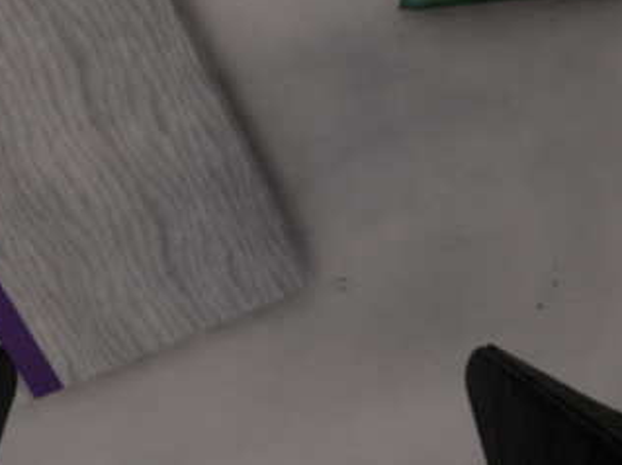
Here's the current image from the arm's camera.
Q1. distance from camera to point column 10, row 106?
A1. 25.9 cm

Q2. Distance of point column 153, row 360 from the lens?
A2. 31.2 cm

Q3. How far is point column 429, row 73 to point column 145, row 133?
A3. 10.8 cm

Q4. Range to point column 462, row 176?
A4. 28.7 cm

Q5. Distance of point column 245, row 86 from the lens?
A5. 27.7 cm

Q6. depth from camera for point column 429, row 73
A6. 27.6 cm

